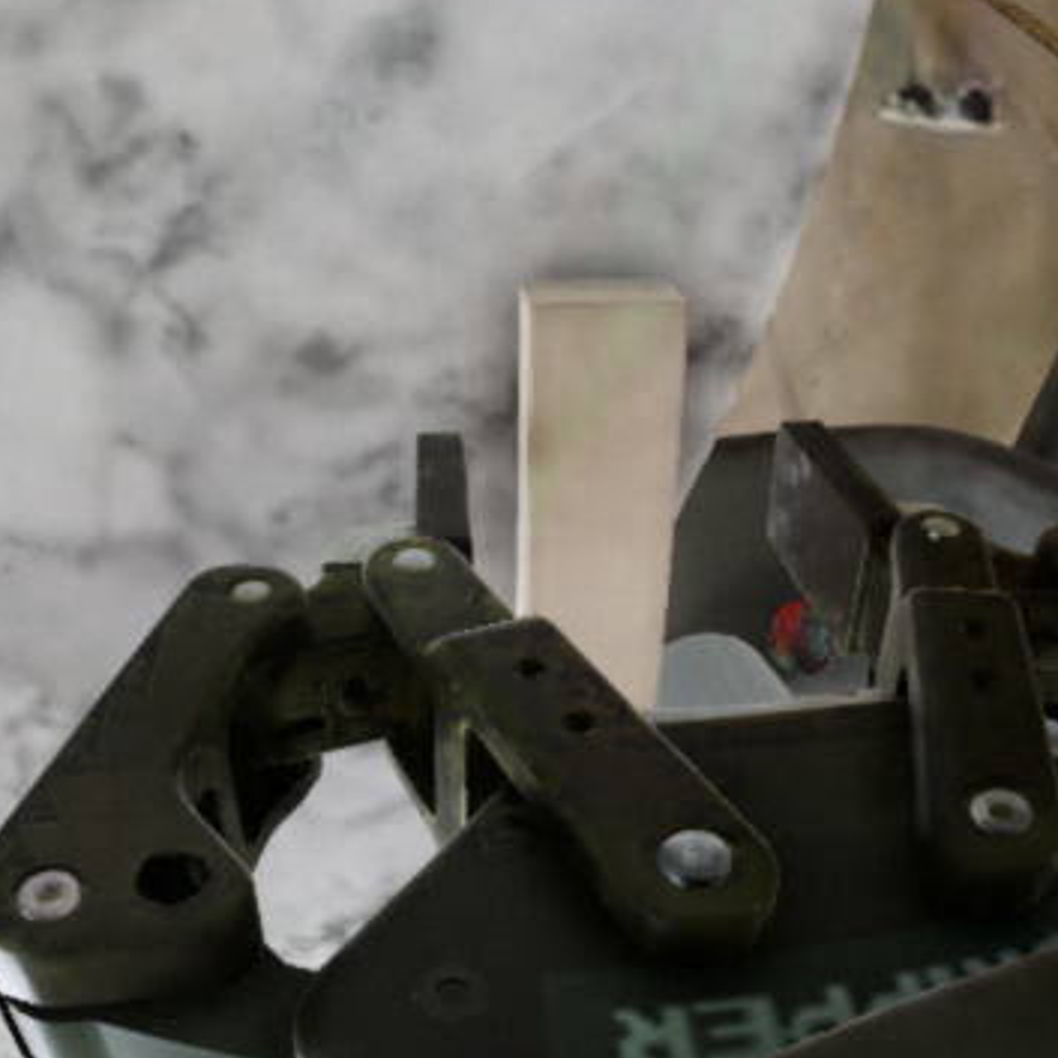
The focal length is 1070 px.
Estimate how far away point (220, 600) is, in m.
0.112
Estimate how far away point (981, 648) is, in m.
0.092
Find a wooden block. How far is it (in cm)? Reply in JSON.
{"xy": [603, 567], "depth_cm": 17.4}
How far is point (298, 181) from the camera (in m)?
0.166
